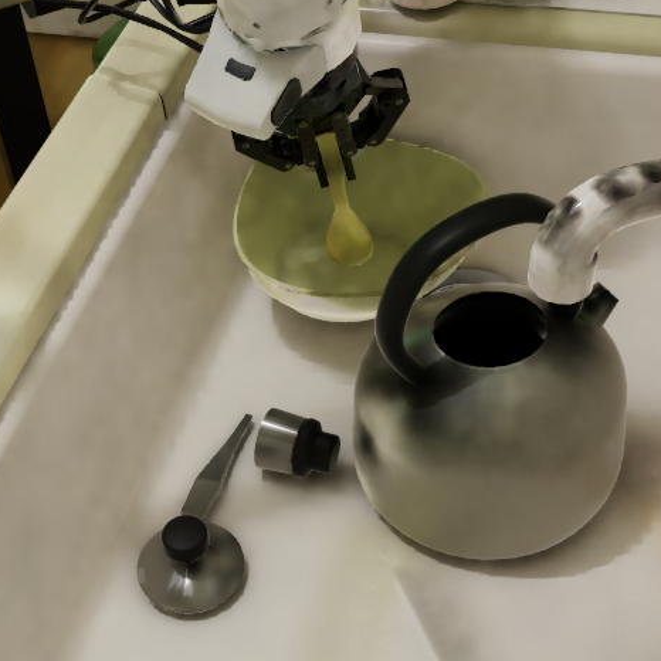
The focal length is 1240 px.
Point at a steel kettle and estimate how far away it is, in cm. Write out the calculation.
Pixel: (451, 446)
Edges: (356, 376), (625, 376)
Size in the image = 625 - 356 = 269 px
Actual size ≈ 17.0 cm
Depth = focal length * actual size / size in the image = 1240 * 17.0 / 269 = 78.4 cm
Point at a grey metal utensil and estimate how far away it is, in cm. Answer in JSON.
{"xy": [213, 481], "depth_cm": 87.8}
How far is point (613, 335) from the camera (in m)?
0.949
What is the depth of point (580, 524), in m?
0.807
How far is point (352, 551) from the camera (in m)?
0.837
